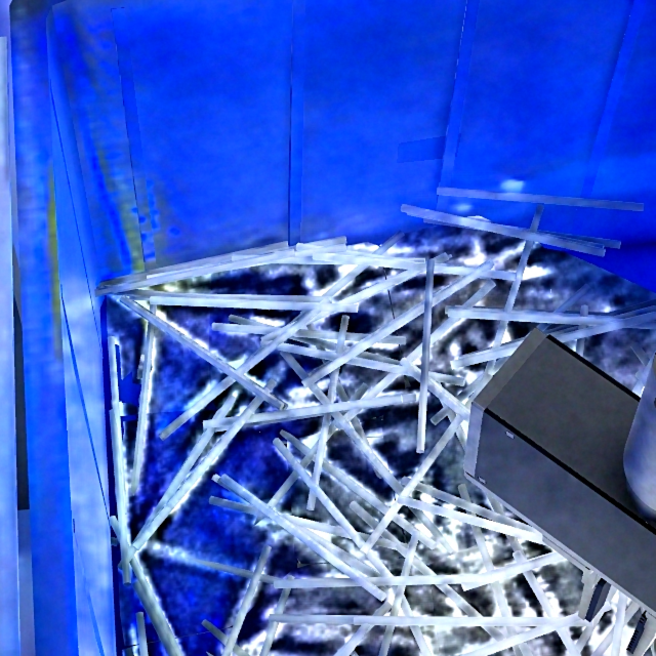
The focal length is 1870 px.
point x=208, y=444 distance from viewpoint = 39.8 inches
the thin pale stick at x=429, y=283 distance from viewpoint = 38.3 inches
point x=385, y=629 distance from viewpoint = 36.3 inches
